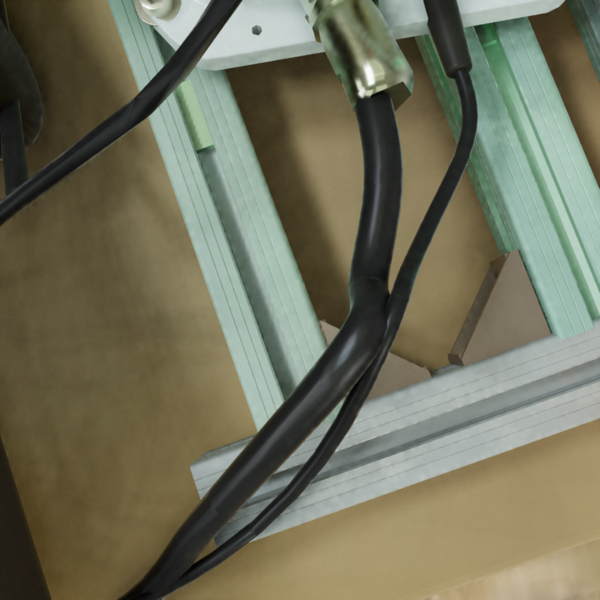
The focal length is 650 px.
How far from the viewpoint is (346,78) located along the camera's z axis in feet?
0.72

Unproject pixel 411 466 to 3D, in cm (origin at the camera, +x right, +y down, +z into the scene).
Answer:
(4.5, 6.8, 26.3)

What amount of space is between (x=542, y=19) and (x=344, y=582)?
0.28 metres

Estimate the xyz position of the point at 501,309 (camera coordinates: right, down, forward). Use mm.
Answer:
(84, 4, 269)

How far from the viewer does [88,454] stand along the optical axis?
308mm

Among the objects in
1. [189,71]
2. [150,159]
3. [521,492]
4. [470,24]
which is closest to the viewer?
[189,71]

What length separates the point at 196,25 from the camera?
0.434ft

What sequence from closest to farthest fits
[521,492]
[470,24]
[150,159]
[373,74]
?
[373,74] < [470,24] < [521,492] < [150,159]

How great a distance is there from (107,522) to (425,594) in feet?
0.50

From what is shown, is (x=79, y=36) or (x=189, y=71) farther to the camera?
(x=79, y=36)

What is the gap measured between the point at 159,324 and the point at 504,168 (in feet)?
0.56

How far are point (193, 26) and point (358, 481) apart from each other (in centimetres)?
19.3

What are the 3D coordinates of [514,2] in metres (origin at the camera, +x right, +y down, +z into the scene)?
(0.081, -0.112, 0.244)

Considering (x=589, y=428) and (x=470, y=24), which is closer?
(x=470, y=24)

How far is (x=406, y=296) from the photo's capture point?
0.19 meters

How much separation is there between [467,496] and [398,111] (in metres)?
0.18

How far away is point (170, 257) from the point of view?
0.31 meters

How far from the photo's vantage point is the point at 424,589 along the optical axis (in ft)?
0.97

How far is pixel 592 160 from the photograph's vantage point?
1.006ft

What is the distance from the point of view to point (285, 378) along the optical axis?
0.28m

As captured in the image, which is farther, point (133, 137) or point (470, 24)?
point (133, 137)

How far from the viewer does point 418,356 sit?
304mm

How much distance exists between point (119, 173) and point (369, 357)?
19.0 cm
